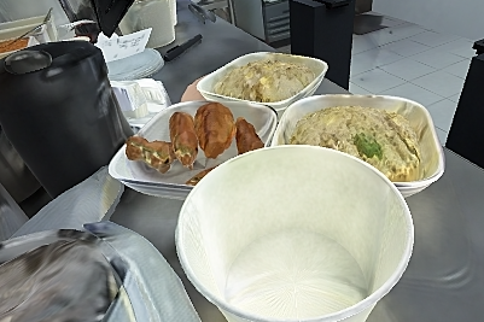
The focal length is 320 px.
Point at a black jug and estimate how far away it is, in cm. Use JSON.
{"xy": [70, 111], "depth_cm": 27.8}
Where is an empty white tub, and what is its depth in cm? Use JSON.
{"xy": [307, 292], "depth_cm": 23.9}
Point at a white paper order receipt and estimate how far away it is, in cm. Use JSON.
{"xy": [116, 44], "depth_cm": 56.2}
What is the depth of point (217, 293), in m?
0.225
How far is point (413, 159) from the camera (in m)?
0.277
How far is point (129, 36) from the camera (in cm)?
56.1
